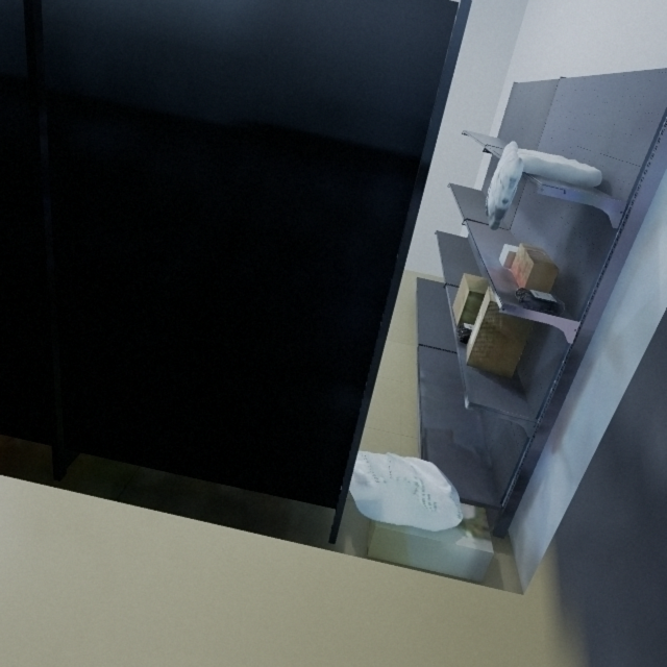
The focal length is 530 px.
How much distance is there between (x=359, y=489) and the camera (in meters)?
2.225

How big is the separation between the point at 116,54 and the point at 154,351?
97.8 centimetres

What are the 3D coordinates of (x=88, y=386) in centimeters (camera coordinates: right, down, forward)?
(-96.1, 20.6, 206.4)

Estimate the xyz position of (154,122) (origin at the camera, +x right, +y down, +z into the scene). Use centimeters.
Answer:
(-55.1, -65.1, 162.5)

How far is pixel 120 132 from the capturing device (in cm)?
165.0

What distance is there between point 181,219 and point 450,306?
6.142ft

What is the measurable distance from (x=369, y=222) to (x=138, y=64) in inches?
32.75

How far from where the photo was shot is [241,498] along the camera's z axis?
2.338 meters

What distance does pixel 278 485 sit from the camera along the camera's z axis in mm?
2157

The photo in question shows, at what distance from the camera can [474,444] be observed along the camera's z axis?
2746 millimetres

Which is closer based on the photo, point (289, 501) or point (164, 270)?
point (164, 270)

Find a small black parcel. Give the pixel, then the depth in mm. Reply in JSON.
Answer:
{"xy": [533, 302], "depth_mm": 1982}

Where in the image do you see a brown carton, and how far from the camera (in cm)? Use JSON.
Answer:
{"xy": [539, 278], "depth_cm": 213.2}

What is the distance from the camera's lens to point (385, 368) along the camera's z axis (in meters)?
3.665

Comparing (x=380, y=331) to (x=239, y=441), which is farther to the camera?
(x=239, y=441)

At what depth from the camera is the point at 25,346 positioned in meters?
2.022

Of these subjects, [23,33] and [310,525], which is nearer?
[23,33]

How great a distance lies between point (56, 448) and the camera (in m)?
2.166

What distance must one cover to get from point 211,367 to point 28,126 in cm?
97.8
